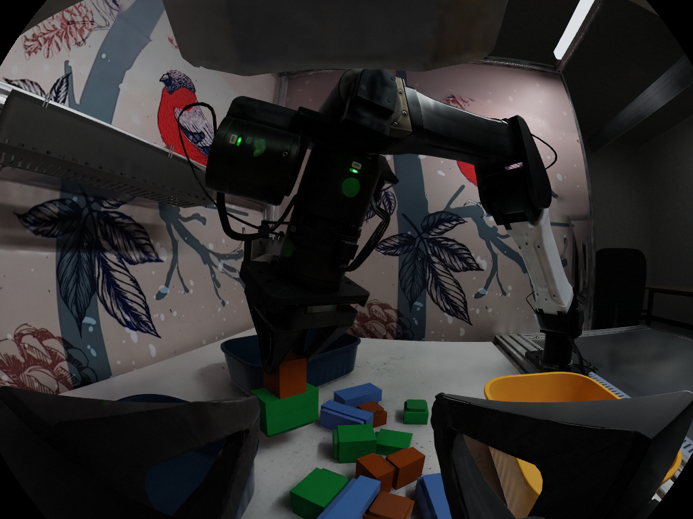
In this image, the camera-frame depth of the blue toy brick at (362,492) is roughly 15.8 centimeters.
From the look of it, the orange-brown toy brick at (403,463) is 19.3 centimeters from the camera.
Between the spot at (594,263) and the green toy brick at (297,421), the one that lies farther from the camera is the spot at (594,263).
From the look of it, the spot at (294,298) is 18.6 centimeters from the camera.
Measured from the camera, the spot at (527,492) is 11.0 centimeters away.
